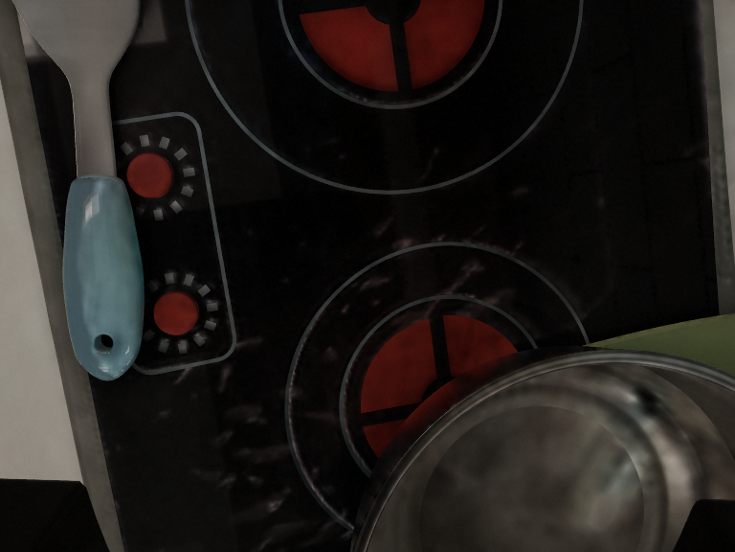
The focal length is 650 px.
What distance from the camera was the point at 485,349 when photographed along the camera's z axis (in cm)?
18.7

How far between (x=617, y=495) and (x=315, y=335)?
0.099 meters

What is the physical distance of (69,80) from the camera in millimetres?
161

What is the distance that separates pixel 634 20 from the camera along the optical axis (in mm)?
184

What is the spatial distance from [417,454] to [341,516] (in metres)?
0.066

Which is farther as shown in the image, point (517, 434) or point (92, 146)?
point (517, 434)

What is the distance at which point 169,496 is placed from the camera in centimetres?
17.8

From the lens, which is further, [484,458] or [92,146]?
[484,458]

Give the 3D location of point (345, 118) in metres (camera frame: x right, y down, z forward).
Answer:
(-0.006, -0.043, 0.175)

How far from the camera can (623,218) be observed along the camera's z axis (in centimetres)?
18.9

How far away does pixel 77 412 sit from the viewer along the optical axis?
172 millimetres

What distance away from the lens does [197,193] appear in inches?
6.75

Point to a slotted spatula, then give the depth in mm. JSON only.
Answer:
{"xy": [62, 31], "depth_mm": 161}

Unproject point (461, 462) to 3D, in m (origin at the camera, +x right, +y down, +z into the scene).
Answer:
(0.026, 0.052, 0.182)

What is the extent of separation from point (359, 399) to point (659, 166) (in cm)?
10.9

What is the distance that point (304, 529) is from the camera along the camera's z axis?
0.605ft

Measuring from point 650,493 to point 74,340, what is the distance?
16.6cm
